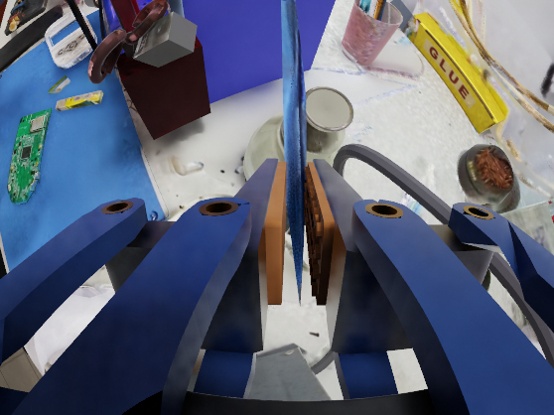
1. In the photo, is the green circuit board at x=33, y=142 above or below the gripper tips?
above
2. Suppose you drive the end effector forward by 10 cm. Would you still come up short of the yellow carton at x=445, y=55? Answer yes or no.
yes
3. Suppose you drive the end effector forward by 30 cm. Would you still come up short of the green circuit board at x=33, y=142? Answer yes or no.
no
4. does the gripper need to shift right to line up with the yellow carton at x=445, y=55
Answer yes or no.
yes
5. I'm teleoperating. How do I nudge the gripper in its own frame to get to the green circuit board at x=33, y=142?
left by 11.3 in; up by 0.9 in; forward by 4.7 in
